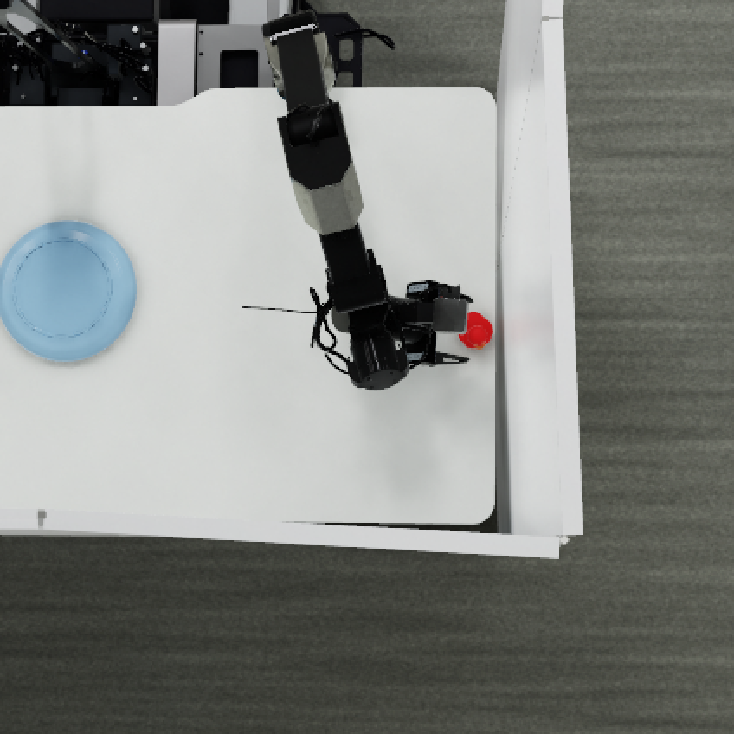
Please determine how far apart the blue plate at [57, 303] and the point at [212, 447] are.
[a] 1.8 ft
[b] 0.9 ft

b

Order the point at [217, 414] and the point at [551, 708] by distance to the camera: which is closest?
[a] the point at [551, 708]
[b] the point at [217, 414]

b

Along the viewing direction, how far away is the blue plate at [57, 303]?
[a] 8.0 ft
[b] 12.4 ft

a

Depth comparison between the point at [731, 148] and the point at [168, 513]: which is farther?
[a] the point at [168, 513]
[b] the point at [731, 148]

b

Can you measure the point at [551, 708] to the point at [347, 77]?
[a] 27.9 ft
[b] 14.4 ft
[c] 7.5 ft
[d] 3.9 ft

d

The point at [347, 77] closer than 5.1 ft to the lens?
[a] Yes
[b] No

b

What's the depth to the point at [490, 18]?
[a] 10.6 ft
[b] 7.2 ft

a

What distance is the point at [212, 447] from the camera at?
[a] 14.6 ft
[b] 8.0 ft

b

